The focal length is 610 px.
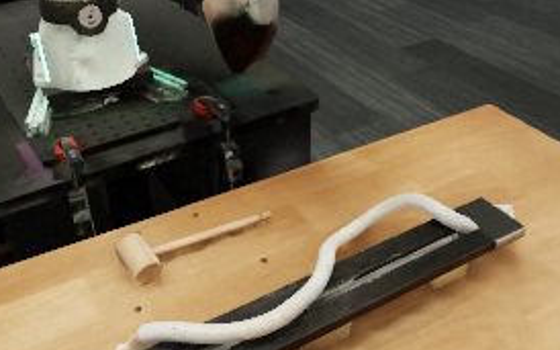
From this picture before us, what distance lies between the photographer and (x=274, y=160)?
1084mm

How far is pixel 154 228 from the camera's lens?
80.4cm

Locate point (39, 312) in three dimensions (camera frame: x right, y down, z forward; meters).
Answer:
(-0.271, 0.155, 0.687)

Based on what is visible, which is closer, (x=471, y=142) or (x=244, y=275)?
(x=244, y=275)

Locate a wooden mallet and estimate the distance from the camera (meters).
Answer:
(140, 265), 0.704 meters

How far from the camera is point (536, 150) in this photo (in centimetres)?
93.7

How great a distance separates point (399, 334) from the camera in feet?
2.137

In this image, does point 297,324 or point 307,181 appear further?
point 307,181

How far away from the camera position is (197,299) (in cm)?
69.8

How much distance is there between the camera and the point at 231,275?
72.9 cm

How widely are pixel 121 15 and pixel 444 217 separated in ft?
1.937

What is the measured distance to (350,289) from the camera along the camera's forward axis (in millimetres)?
627

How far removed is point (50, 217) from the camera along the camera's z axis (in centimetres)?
167.5

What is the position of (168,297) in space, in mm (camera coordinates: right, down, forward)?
(-128, 141, 701)

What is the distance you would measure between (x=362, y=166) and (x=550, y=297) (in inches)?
12.66

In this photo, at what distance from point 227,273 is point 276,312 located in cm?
16.8

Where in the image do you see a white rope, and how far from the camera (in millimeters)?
[240,334], 559 millimeters

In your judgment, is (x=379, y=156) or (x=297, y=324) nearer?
(x=297, y=324)

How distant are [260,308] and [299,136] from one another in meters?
0.519
